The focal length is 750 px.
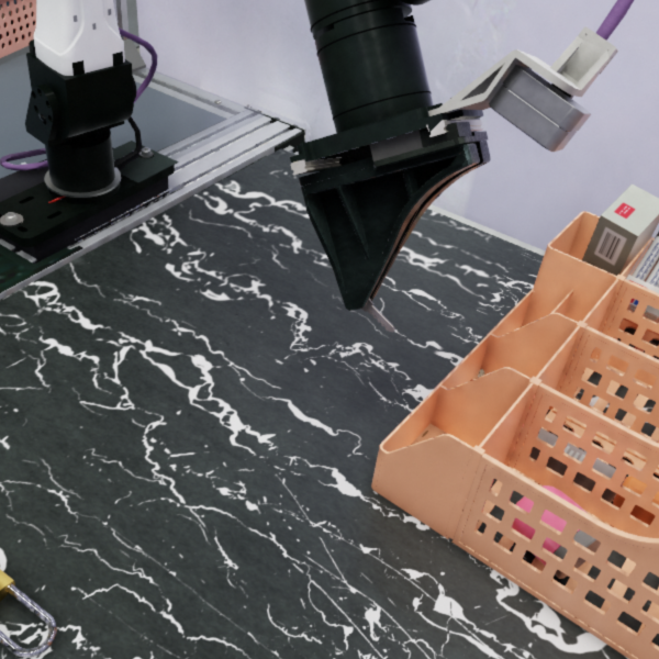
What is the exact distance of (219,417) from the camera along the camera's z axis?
56.8 centimetres

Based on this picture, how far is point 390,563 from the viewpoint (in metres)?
0.485

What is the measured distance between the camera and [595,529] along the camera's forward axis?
41.7 centimetres

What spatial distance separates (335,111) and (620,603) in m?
0.325

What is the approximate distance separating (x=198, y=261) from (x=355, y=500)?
12.04 inches

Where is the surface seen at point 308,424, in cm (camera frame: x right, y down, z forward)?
(-1.6, 7.3, 57.1)

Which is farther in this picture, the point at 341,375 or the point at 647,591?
the point at 341,375

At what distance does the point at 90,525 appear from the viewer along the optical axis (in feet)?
1.594

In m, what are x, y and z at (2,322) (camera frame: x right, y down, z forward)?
(-0.275, -0.006, 0.626)

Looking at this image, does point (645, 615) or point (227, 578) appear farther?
point (227, 578)

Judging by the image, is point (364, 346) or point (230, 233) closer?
point (364, 346)

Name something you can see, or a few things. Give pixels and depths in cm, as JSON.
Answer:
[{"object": "orange compartment organizer", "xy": [439, 440], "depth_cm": 46.1}]

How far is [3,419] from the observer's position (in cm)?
54.7

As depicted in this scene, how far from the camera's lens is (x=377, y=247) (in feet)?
1.435

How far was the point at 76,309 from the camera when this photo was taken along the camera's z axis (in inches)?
25.52

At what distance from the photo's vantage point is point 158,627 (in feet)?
1.438

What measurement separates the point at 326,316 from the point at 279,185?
236 millimetres

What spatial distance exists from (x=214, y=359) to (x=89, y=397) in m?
0.103
